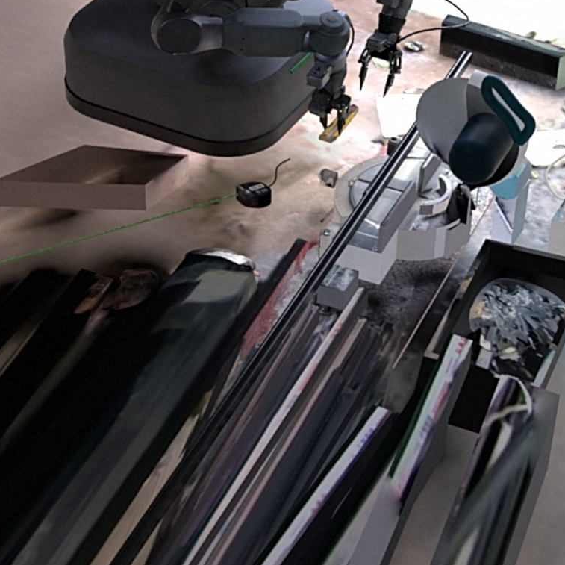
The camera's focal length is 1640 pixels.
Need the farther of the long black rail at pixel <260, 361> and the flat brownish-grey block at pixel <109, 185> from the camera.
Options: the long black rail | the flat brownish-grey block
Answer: the flat brownish-grey block
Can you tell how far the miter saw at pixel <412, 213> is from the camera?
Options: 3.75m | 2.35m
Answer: 3.75m
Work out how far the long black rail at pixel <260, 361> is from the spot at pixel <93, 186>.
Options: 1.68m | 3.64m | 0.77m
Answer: 0.77m
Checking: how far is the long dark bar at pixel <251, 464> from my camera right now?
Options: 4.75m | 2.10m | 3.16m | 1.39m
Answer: 3.16m
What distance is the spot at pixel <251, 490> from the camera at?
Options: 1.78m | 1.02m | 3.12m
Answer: 3.12m
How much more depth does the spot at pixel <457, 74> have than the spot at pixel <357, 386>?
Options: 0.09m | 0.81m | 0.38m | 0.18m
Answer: 0.81m
